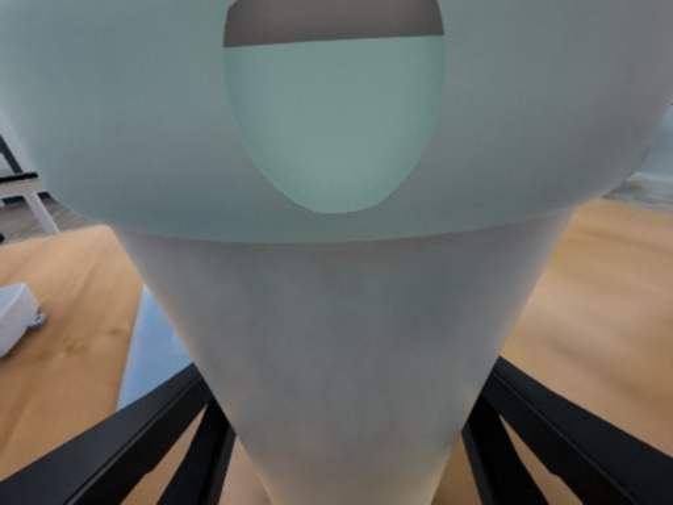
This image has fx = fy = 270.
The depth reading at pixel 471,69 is 0.014 meters.
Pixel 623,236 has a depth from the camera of 0.336 meters.
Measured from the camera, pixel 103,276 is 0.351 meters away.
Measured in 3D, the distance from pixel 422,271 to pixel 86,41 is 0.027 meters.
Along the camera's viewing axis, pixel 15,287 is 0.282 meters out.
